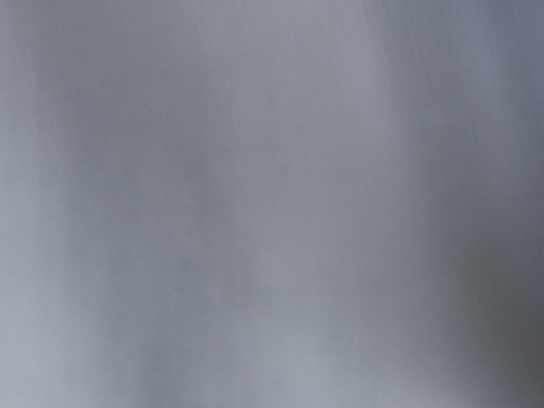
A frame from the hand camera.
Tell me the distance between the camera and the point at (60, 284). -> Somewhere near 210 millimetres.
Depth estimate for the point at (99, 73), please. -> Close to 213 millimetres.
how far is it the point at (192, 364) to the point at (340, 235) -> I'd say 45 millimetres.
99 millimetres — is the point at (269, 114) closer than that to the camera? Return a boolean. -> false
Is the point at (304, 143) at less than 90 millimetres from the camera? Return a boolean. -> false
